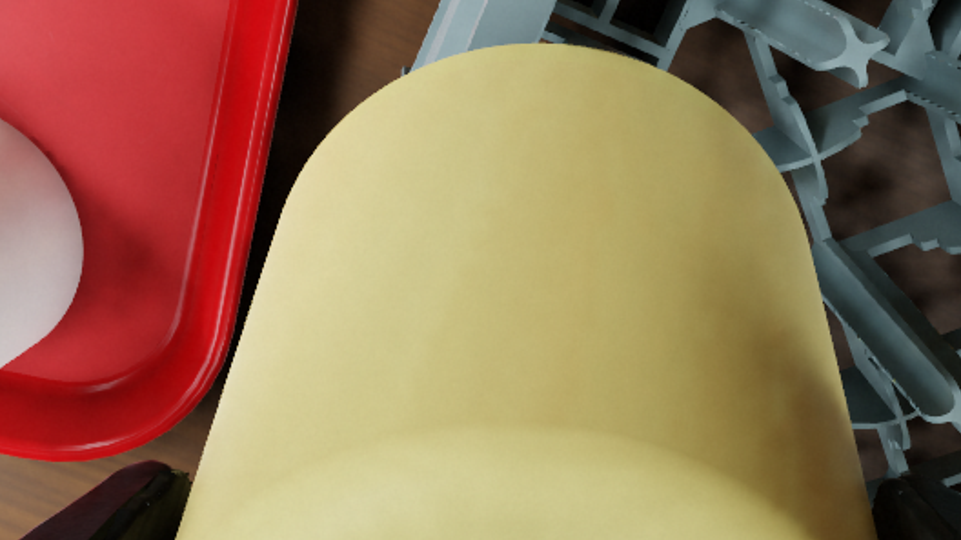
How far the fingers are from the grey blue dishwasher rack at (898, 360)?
about 6.2 inches
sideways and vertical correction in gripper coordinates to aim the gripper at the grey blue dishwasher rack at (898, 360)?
3.0 inches to the right / 2.7 inches down
